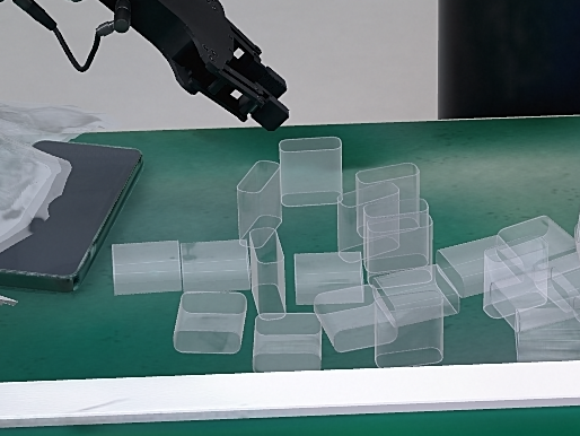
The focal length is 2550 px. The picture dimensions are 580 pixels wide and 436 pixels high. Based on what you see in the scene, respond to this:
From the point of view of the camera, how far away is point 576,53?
180.9cm

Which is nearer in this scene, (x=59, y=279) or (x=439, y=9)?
(x=59, y=279)

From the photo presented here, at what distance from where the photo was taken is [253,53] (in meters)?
1.640

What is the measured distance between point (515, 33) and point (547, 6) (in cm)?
3.1

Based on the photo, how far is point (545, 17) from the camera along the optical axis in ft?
5.856

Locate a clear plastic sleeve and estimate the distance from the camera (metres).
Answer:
[421,317], 1.524 metres

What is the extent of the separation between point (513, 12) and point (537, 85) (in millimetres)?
60

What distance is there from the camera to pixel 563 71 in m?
1.812

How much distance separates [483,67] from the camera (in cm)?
181.7

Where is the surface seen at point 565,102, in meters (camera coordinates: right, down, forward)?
(0.198, -0.083, 1.826)

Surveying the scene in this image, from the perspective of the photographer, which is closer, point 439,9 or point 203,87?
point 203,87

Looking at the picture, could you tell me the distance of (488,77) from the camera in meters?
1.820

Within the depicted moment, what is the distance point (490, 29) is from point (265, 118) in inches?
9.93

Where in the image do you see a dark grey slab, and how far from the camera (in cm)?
(98,165), 172.6 cm

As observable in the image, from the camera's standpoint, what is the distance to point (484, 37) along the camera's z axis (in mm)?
1804

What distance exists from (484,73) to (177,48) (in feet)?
1.036

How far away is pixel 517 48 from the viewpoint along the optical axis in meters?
1.799

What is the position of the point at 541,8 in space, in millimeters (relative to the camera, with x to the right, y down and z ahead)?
(176, -147, 1781)
